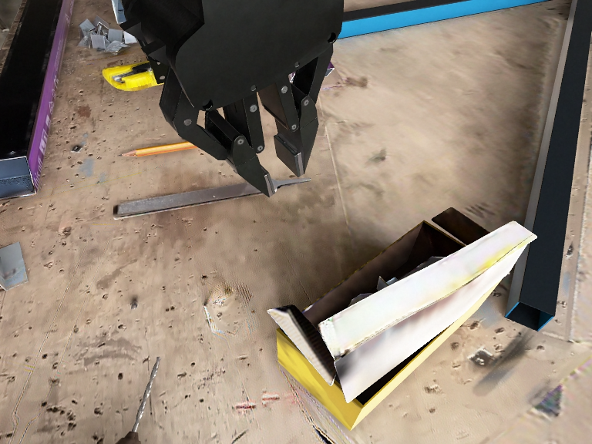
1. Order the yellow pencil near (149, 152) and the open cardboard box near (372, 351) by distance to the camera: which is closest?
the open cardboard box
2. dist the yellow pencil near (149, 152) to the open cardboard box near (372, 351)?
0.327 m
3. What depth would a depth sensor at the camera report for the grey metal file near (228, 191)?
0.394 m
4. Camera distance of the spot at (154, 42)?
0.160 m
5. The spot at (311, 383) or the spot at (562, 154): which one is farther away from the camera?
the spot at (562, 154)
